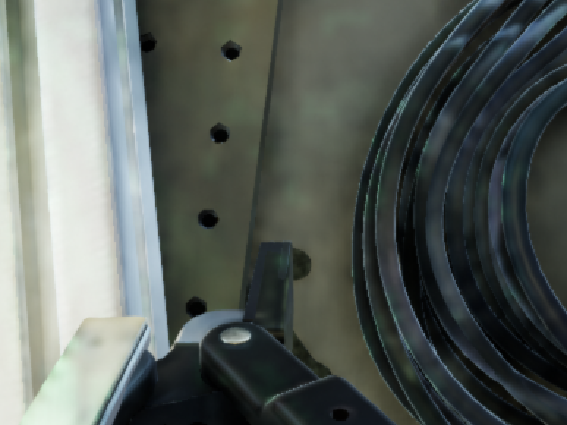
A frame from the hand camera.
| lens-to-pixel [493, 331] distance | 7.5in |
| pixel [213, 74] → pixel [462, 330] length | 4.0in |
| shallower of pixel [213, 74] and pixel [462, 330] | pixel [462, 330] |
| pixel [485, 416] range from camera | 6.4in |
